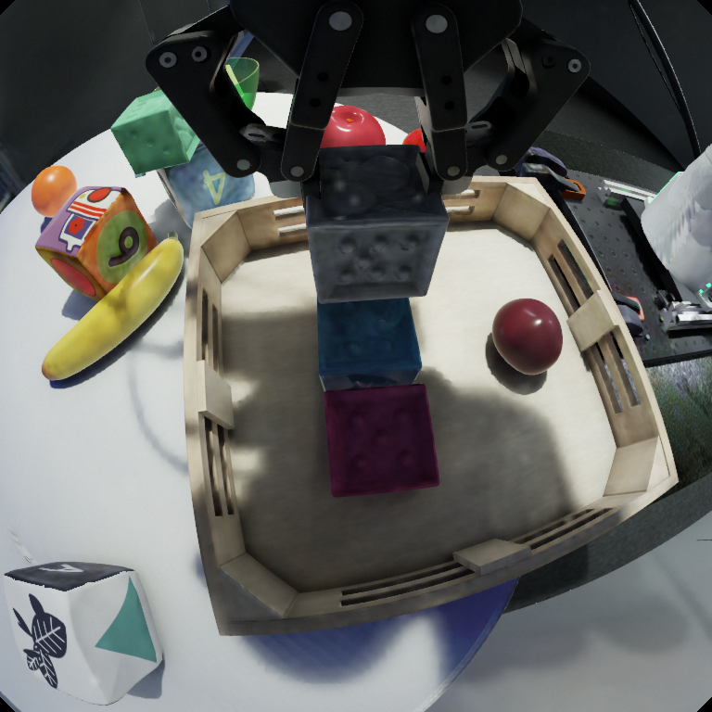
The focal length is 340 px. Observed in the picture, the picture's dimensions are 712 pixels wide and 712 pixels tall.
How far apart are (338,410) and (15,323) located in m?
0.40

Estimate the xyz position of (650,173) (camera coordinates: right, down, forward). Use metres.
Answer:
(0.613, -0.379, 0.444)

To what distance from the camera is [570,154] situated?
1.405 feet

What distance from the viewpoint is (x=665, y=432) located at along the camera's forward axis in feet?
0.53

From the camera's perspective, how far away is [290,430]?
21.4 cm

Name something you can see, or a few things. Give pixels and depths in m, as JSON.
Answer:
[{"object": "grey toy block", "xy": [380, 189], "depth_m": 0.126}, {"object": "magenta toy block", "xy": [377, 459], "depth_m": 0.160}, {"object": "yellow banana", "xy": [89, 343], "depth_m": 0.208}, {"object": "dark red toy plum", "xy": [524, 325], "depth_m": 0.197}]

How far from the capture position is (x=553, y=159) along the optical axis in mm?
329

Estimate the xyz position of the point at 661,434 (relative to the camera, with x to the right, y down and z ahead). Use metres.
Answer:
(0.207, 0.053, 0.160)

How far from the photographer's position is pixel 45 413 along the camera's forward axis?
0.698ft

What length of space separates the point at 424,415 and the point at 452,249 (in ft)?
0.55

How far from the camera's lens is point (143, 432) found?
0.696 ft

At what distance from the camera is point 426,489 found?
199mm

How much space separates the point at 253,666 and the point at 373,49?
1.019 ft

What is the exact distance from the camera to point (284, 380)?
0.744 feet

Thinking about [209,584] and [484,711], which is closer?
[209,584]

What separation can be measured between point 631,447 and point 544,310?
0.416ft

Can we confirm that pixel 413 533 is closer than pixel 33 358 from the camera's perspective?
Yes

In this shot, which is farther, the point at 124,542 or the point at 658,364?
the point at 658,364
